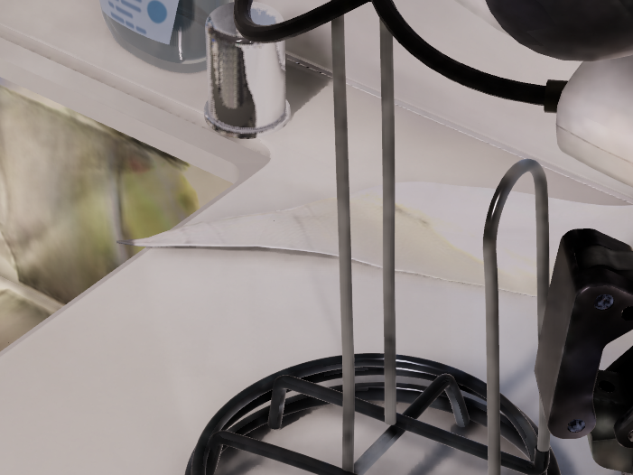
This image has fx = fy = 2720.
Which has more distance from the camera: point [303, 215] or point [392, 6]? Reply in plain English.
Point [303, 215] is deeper.

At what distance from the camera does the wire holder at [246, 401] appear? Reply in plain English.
About 1.20 m from the camera.

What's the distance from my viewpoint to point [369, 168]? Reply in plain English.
1.40 m, roughly.

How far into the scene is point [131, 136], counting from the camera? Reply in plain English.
Point [131, 136] sits about 1.45 m away.

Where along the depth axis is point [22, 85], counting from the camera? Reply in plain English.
Point [22, 85] sits about 1.49 m away.

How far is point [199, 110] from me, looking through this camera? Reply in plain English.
1.44 m from the camera.

